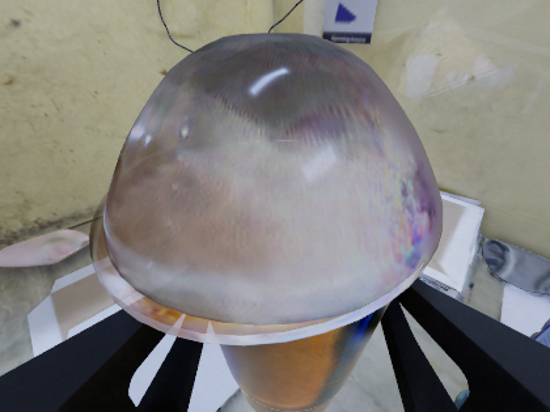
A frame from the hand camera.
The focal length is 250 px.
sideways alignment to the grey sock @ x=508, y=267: right: 313 mm
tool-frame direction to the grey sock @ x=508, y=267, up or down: down
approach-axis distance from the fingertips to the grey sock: 177 mm
